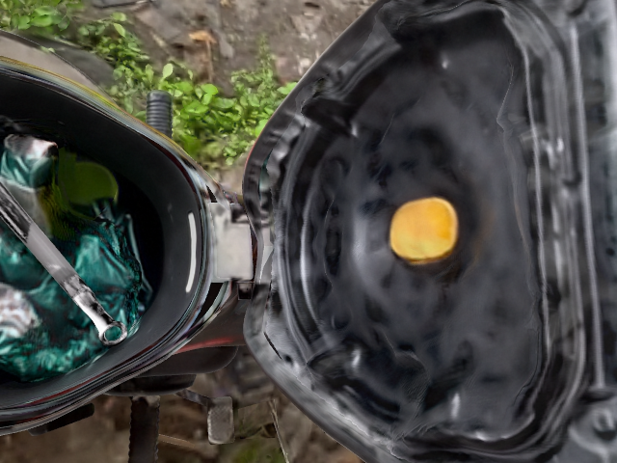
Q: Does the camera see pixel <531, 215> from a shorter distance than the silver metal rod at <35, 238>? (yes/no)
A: yes
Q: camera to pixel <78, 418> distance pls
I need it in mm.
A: 549
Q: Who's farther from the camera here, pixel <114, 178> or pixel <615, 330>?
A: pixel <114, 178>
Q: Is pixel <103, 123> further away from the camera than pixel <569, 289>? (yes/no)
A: yes
